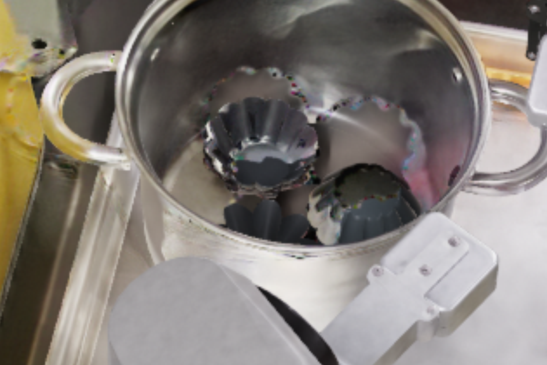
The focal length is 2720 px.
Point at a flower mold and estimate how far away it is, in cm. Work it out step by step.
Location: (257, 164)
Edge pixels: (208, 136), (316, 151)
Size in the image = √((316 - 208)² + (151 - 136)²) = 109 px
True size ≈ 6.2 cm
Depth = focal length · true size / size in the image = 2720 · 6.2 / 109 = 154.7 cm
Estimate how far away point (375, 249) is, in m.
1.415
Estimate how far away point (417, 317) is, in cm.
118.8
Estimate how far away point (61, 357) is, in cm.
144.7
